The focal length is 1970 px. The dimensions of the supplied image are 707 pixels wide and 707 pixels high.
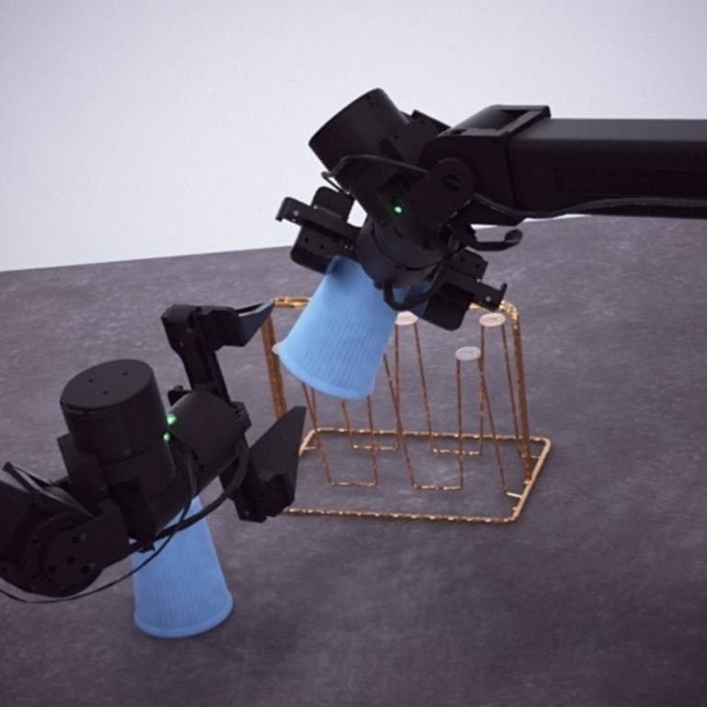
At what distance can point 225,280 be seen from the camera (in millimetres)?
2196

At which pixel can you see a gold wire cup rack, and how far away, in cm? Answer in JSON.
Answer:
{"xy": [410, 318], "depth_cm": 170.0}

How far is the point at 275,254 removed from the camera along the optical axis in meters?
2.258

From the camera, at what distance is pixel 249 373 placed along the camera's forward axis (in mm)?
1969

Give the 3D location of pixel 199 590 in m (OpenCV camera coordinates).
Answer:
(-0.121, 0.185, 1.540)

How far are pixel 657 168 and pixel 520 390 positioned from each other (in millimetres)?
517

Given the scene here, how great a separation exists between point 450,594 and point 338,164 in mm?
417

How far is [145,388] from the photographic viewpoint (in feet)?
4.163

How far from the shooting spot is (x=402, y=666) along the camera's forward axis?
1.473 meters

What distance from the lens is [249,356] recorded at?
2005 millimetres

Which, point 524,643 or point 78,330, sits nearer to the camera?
point 524,643

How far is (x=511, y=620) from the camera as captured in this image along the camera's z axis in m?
1.509

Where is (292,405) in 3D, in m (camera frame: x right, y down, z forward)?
(-0.059, 0.050, 1.892)

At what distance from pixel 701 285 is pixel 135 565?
750 mm

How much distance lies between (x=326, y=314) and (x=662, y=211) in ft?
1.212

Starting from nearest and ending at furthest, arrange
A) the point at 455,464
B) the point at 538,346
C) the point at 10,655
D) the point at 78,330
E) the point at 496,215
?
1. the point at 496,215
2. the point at 10,655
3. the point at 455,464
4. the point at 538,346
5. the point at 78,330

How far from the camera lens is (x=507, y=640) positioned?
148.6cm

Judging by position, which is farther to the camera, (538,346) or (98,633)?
(538,346)
